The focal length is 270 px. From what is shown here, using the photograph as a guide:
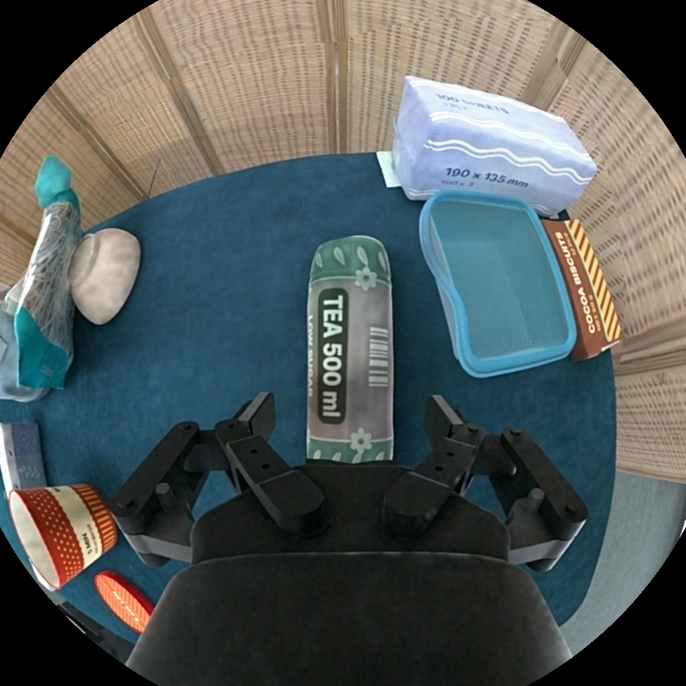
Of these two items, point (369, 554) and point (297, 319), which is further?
point (297, 319)

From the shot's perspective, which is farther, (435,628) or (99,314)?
(99,314)

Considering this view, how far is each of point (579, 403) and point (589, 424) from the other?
0.106 ft

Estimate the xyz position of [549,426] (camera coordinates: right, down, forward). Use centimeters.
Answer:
(20.1, 8.1, 19.9)

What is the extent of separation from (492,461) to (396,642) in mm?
100

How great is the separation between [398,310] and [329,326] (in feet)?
0.265

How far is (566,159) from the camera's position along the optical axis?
0.474 feet

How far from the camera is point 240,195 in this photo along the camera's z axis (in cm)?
24.9

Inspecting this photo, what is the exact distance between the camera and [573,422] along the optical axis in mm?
198

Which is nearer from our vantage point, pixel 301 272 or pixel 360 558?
pixel 360 558

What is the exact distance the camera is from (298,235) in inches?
9.32

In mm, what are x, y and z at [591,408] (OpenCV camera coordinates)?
(275, 73, 199)

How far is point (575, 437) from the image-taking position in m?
0.195

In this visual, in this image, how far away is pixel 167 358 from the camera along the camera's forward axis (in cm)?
21.8

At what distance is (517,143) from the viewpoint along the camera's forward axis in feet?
0.472

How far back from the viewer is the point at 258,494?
0.197 ft

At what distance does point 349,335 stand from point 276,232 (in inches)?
5.64
